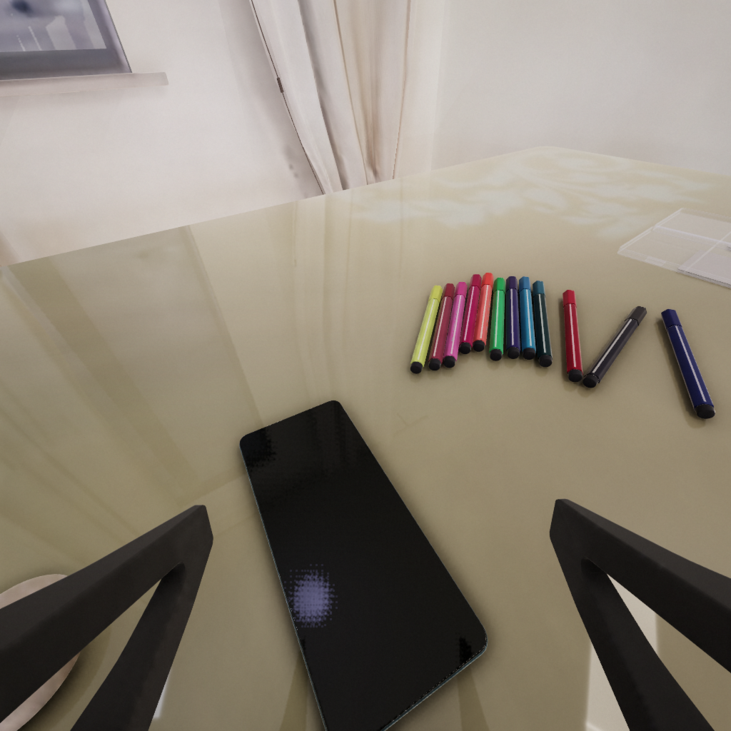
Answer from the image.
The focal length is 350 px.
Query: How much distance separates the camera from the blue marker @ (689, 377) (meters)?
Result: about 0.258 m
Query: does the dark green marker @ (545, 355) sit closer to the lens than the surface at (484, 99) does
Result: yes
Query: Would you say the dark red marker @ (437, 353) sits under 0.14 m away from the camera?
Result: no
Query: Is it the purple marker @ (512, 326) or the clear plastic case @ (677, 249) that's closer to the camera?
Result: the purple marker
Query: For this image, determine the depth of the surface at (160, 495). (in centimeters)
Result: about 21.2 cm
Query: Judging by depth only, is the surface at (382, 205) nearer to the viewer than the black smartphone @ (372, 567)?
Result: no
